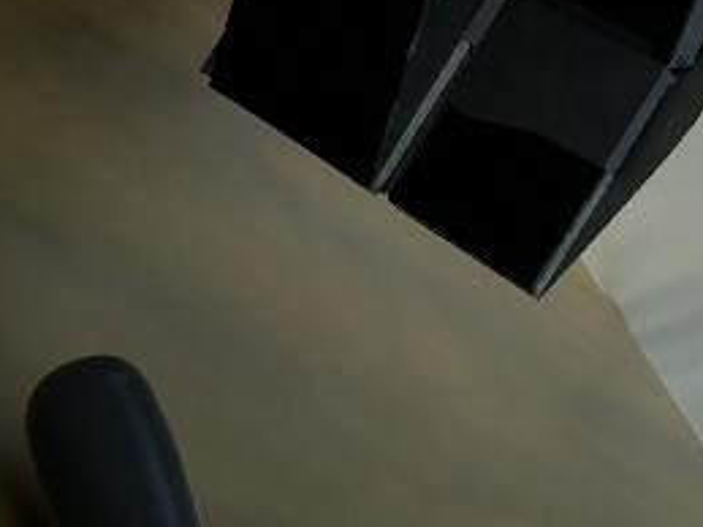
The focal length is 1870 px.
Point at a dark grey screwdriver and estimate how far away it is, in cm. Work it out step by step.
Pixel: (128, 468)
Endpoints: (38, 476), (173, 431)
Size in pixels = sqrt((173 - 38)**2 + (476 - 431)**2) = 142 px
Real size ~ 2.1 cm
Depth = focal length * real size / size in pixels = 1870 * 2.1 / 142 = 27.7 cm
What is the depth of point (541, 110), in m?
0.272
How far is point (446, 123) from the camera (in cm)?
27.8
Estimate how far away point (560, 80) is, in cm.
27.2
